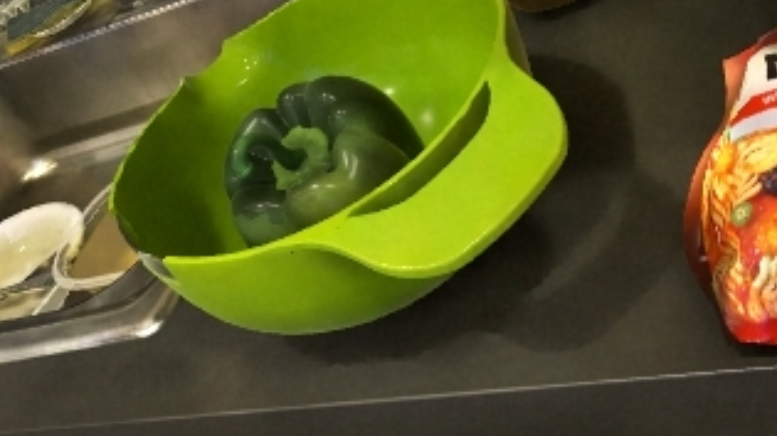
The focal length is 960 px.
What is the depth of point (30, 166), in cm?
103.4
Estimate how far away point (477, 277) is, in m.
0.405
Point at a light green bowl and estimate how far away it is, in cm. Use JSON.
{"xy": [178, 200], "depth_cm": 45.1}
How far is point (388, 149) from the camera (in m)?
0.377
